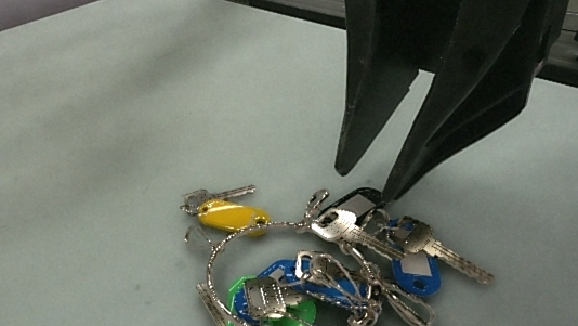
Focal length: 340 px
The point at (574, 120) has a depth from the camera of 29.3 cm.
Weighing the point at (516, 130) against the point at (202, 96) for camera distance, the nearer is the point at (516, 130).
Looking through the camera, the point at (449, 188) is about 23.7 cm away.
